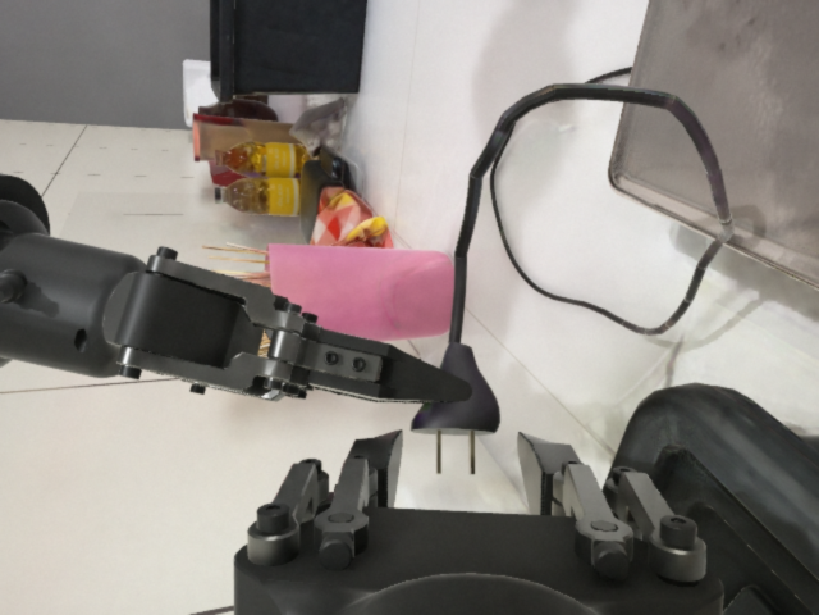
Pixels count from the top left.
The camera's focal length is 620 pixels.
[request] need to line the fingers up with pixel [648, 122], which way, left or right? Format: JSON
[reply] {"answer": "right"}
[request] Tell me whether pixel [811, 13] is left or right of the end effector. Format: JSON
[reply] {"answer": "right"}
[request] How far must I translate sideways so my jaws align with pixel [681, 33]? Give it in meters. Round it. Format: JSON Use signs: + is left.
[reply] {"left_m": -0.11}
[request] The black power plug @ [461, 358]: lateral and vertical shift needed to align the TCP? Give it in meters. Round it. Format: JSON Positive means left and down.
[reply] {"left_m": 0.00, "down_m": -0.03}
